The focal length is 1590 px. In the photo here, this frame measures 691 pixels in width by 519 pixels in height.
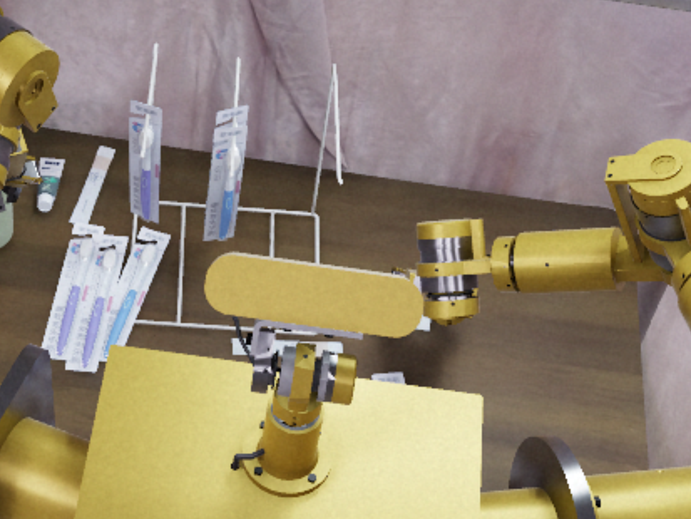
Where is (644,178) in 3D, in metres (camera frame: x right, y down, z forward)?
(0.286, -0.078, 1.528)

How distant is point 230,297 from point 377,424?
210 millimetres

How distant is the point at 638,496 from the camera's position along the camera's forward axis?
4.317 feet

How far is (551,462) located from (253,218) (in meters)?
0.97

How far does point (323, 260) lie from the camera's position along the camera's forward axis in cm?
217.2

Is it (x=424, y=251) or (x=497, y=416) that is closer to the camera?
(x=424, y=251)

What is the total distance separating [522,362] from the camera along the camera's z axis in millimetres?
2108

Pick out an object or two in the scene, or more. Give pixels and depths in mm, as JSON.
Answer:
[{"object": "toothbrush packet", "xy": [226, 190], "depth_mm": 1968}]

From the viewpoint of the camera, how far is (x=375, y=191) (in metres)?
2.26

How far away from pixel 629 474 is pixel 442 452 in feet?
0.61

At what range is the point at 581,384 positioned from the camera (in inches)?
82.63

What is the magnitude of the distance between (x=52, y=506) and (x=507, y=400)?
36.32 inches

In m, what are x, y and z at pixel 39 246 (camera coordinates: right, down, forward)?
(-0.413, -0.017, 2.123)

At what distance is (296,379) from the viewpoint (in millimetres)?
1126

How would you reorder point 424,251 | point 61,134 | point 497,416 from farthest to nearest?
1. point 61,134
2. point 497,416
3. point 424,251

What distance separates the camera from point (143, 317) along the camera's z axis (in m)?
2.07

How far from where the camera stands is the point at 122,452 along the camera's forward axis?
1.22 m
